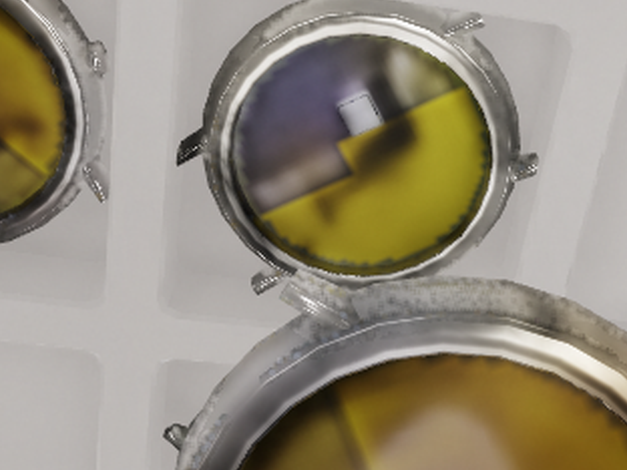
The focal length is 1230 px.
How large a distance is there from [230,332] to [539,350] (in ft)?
0.40

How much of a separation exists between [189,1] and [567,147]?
0.07 metres

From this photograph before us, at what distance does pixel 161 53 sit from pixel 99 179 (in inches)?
1.15

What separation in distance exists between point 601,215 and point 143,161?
86mm

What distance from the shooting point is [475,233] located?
22.1cm

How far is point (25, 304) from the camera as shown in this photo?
224 millimetres

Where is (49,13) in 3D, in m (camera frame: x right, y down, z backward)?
(-0.042, -0.036, -0.207)

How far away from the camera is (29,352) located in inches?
9.57

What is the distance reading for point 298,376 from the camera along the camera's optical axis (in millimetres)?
112

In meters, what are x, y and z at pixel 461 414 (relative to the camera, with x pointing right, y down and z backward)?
(0.014, 0.017, -0.114)

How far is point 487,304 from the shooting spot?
0.361ft

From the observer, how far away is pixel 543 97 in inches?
8.52

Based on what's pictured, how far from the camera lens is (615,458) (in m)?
0.11

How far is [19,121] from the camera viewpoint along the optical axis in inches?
8.55

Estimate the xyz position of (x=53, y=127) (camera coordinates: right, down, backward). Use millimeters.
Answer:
(-44, -18, -217)

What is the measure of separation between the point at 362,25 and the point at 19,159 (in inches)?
2.54

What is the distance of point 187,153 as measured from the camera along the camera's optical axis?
21.6 cm

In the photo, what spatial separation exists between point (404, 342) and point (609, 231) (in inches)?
5.22
